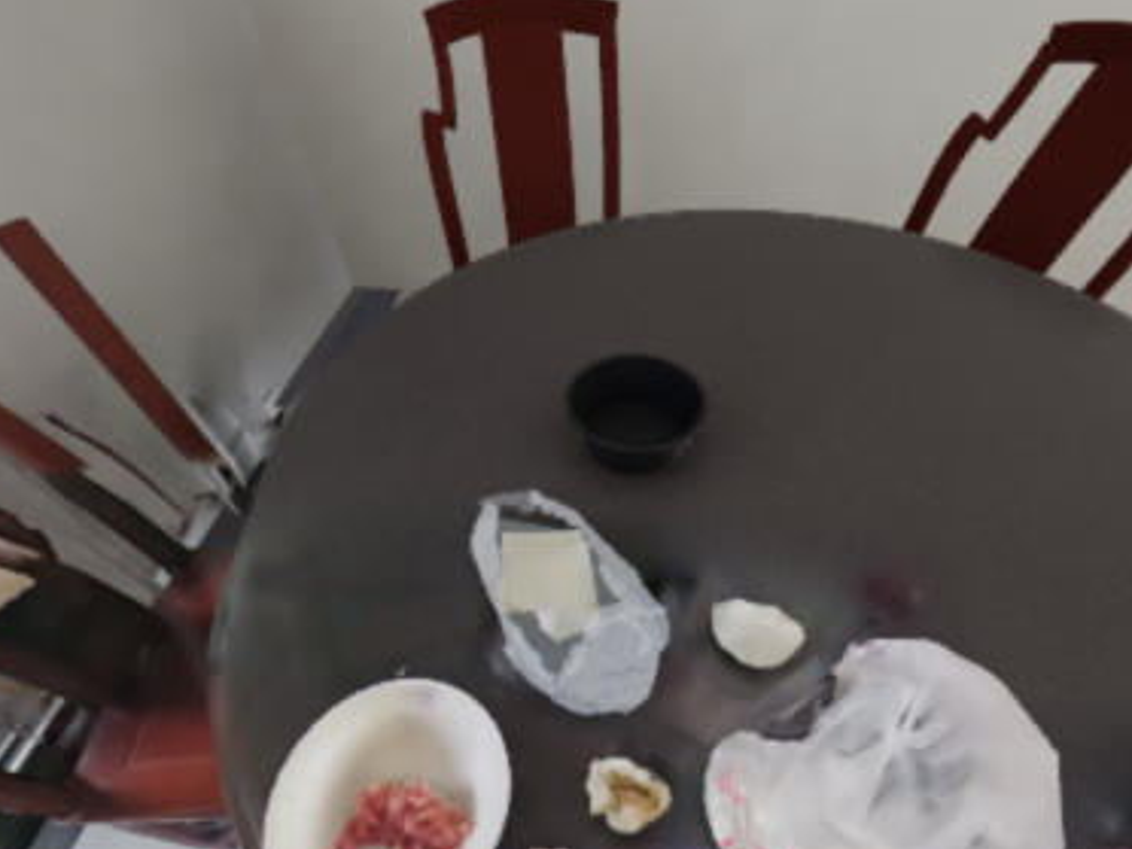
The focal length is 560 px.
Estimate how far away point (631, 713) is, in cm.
51.1
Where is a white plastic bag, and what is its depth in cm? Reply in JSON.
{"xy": [896, 786], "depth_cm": 40.7}
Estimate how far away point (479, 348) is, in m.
0.83
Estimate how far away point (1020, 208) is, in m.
1.17
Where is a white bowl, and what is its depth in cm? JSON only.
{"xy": [451, 728], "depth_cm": 47.3}
